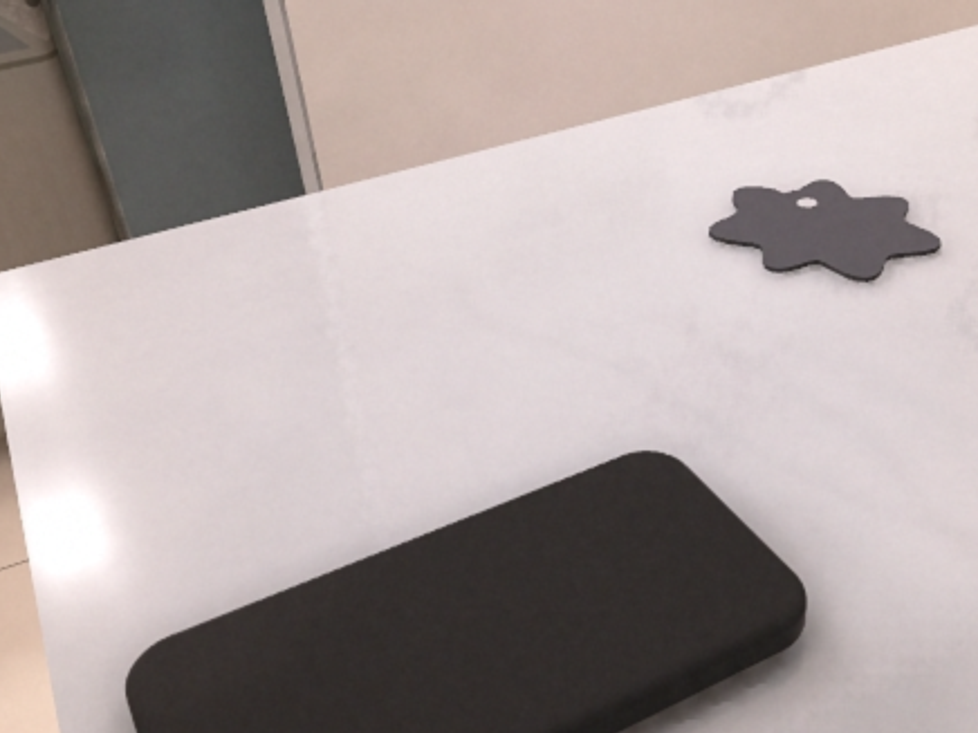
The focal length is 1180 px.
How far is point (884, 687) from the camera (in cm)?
28.8
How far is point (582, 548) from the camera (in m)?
0.32
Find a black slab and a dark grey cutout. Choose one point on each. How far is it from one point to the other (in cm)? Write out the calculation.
Black slab: at (333, 709), depth ≈ 27.5 cm
Dark grey cutout: at (790, 245), depth ≈ 45.9 cm
Offset across the image ≈ 19.0 cm
Depth offset = 45.9 - 27.5 = 18.4 cm
Straight-line distance = √(offset across the image² + depth offset²) = √(19.0² + 18.4²) = 26.4 cm
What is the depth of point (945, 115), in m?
0.56
